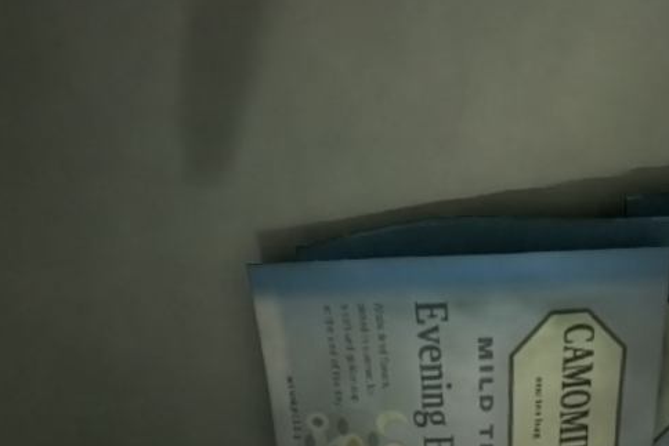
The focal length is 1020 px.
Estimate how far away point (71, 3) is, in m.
0.175
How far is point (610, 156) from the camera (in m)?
0.190
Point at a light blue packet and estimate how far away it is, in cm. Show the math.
Location: (379, 358)
Edge pixels: (271, 404), (657, 388)
Apparent size = sqrt((657 - 271)^2 + (404 - 388)^2) = 386 px
Physical size: about 7.6 cm
Distance from the camera = focal length * physical size / apparent size = 1020 * 7.6 / 386 = 20.1 cm
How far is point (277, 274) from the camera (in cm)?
19.1
